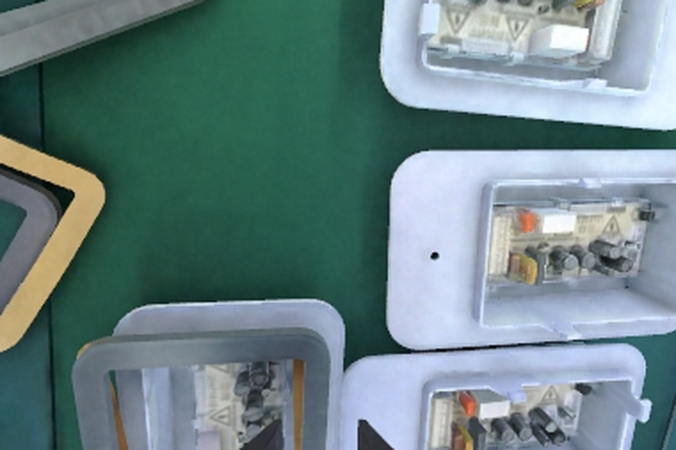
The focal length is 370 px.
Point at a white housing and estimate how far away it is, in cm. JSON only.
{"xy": [563, 281], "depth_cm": 21.5}
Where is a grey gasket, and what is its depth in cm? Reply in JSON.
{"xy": [96, 441], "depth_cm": 14.4}
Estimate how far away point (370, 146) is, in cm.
19.1
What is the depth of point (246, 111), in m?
0.178
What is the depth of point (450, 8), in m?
0.172
